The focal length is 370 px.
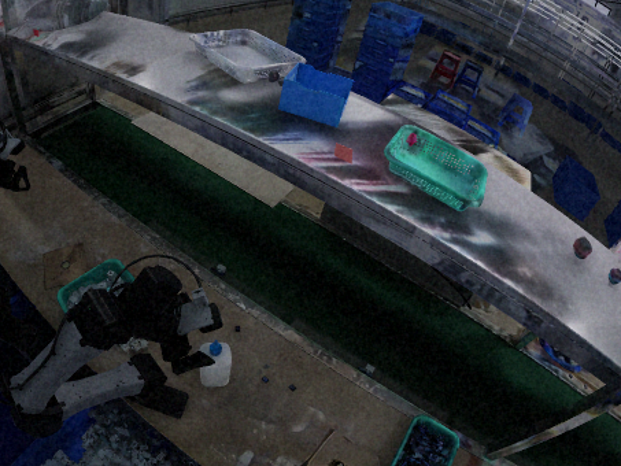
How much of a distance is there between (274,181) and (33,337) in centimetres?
100.1

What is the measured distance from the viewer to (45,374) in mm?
422

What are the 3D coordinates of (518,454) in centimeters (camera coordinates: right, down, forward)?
(65.6, 65.5, 87.0)

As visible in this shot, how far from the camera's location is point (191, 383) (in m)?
0.829

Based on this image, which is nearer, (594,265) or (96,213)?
(594,265)

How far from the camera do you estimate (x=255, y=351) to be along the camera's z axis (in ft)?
3.058

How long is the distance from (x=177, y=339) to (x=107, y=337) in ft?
0.515

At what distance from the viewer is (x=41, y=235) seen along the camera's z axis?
0.994m

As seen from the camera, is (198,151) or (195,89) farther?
(198,151)

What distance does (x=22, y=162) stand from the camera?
3.904ft

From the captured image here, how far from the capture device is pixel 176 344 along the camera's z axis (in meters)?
0.595

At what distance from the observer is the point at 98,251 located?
1013 mm

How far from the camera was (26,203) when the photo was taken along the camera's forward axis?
106.1 centimetres

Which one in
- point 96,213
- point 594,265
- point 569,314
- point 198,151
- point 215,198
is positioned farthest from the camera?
point 198,151

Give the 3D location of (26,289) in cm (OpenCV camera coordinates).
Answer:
(-82.9, 16.1, 85.5)

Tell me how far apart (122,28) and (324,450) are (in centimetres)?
144.8

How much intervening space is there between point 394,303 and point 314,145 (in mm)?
642
